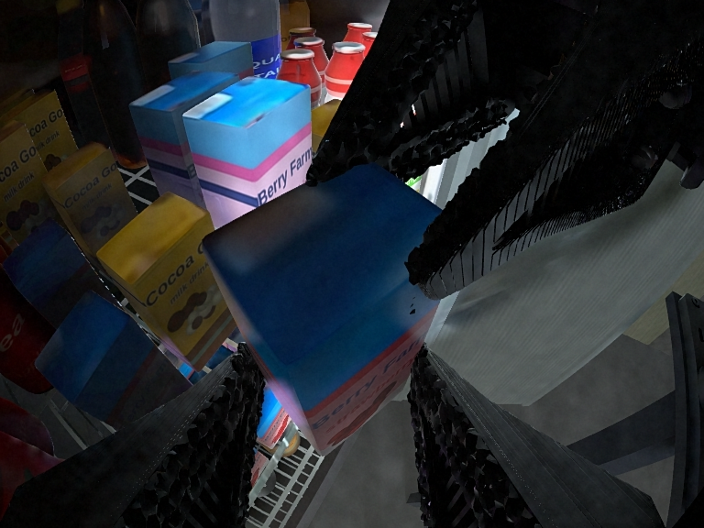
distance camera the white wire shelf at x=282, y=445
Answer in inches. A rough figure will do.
11
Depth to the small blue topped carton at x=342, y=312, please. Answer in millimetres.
47
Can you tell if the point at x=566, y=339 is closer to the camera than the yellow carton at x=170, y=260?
No.
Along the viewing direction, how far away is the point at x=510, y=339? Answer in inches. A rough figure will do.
30
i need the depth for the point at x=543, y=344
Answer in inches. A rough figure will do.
30
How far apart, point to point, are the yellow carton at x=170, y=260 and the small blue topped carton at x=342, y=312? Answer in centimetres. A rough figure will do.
11
